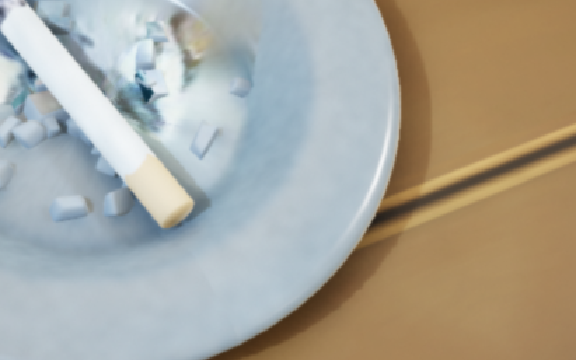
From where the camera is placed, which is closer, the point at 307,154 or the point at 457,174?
the point at 307,154

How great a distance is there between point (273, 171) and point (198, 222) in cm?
1.8

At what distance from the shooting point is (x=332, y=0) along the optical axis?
0.693 ft

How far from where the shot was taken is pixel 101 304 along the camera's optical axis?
0.17m

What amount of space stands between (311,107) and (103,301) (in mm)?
57

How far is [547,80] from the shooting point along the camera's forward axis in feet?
0.76

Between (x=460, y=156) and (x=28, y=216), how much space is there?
9.2 centimetres

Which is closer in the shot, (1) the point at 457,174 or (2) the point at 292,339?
(2) the point at 292,339

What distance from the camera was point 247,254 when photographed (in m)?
0.18

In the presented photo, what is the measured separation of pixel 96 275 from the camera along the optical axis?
0.18m

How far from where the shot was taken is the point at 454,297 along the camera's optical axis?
0.669ft

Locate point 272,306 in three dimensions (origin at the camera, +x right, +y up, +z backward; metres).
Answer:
(-0.003, -0.022, -0.178)

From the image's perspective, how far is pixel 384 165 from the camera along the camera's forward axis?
19.5 centimetres

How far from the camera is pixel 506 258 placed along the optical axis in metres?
0.21

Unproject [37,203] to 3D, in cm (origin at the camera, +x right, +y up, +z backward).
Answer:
(-5.0, -0.5, -19.8)

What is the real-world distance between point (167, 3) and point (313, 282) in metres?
0.08

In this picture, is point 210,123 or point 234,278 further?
point 210,123
